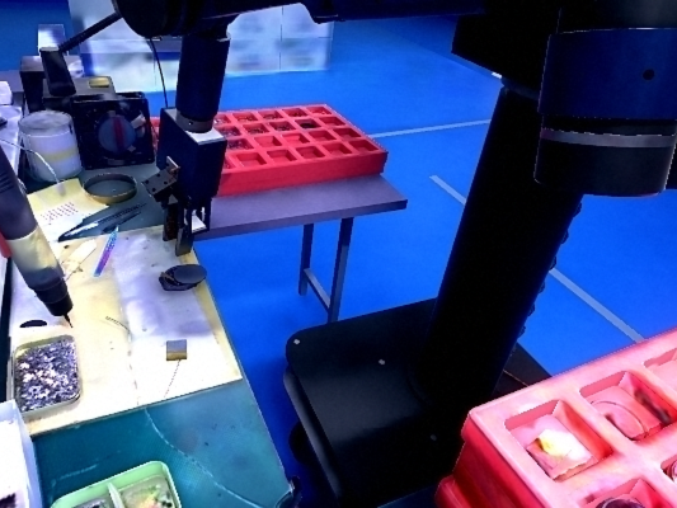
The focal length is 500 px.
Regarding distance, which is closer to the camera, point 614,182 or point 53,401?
point 614,182

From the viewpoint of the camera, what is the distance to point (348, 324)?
3.806 feet

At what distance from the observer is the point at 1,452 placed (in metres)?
0.376

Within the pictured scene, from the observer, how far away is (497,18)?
2.198 ft

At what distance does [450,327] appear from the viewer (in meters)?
0.898

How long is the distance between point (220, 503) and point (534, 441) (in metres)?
0.266

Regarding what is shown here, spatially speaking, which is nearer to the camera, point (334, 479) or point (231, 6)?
point (231, 6)

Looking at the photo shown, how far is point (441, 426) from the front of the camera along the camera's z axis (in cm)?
96.4

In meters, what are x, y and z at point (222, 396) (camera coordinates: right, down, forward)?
(-0.121, 0.150, 0.516)

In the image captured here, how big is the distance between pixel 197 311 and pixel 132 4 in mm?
344

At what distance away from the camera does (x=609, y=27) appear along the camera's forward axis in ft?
0.899

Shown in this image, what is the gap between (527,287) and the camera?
2.663ft

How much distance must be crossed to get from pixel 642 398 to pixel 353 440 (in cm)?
56.3

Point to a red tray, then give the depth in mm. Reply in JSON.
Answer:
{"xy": [300, 154], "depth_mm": 1213}

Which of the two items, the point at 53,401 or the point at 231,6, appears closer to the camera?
the point at 231,6

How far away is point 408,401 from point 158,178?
0.665 m

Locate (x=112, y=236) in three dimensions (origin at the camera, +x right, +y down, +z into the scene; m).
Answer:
(-0.328, -0.025, 0.707)

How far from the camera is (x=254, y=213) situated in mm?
1041
